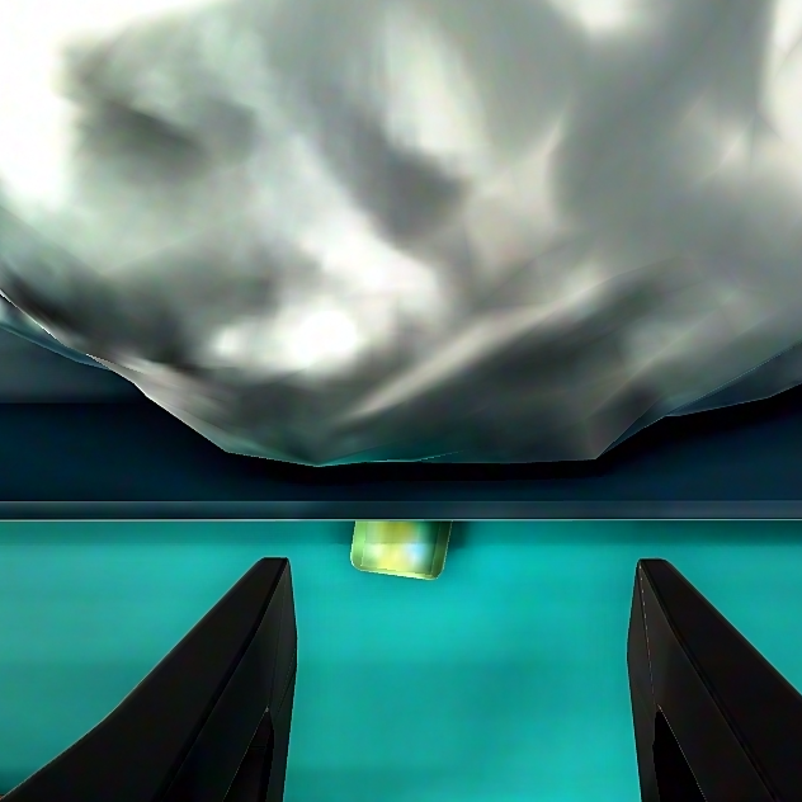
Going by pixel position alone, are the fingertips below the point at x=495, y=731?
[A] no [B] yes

A

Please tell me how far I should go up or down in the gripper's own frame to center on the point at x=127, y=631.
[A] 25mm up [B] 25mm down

B

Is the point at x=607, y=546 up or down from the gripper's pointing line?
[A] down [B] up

A

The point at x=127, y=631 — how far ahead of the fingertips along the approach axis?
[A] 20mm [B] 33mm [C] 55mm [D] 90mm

A

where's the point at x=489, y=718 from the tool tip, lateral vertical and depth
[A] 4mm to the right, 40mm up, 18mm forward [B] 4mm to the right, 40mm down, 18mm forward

B

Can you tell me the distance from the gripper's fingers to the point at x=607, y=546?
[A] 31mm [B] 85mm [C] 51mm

A

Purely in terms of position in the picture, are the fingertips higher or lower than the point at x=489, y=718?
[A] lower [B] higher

B

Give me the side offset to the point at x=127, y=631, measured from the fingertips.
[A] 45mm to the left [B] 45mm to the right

A

